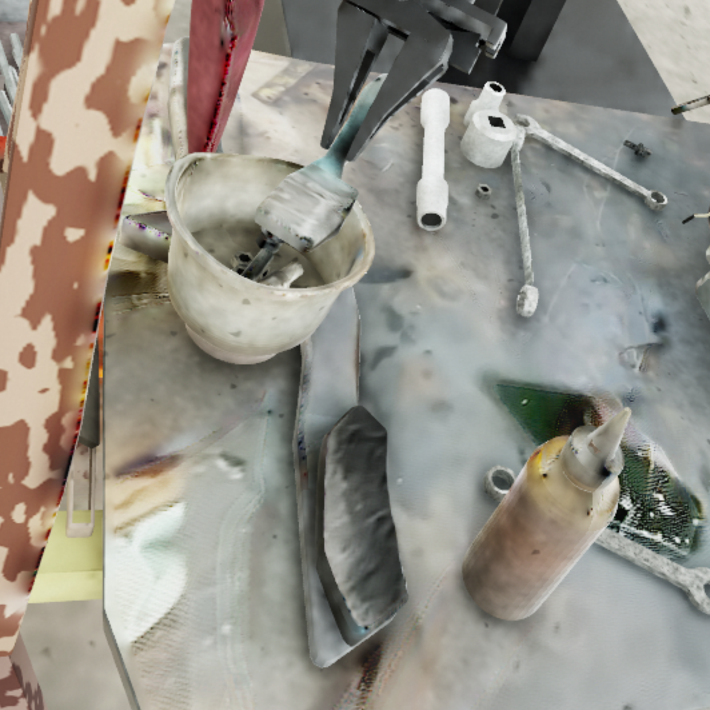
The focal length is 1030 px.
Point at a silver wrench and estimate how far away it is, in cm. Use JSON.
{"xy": [691, 583], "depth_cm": 58.5}
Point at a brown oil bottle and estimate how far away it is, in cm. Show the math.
Position in the image: (498, 579)
Opposite edges: (507, 493), (585, 552)
Span in pixels = √((585 - 507)² + (552 - 493)²) = 98 px
Physical span ≈ 4.6 cm
Depth = focal length × physical span / span in pixels = 1030 × 4.6 / 98 = 48.3 cm
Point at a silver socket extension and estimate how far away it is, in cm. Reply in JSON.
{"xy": [435, 218], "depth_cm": 72.4}
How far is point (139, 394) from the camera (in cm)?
55.1
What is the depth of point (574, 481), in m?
0.474
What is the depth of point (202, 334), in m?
0.552
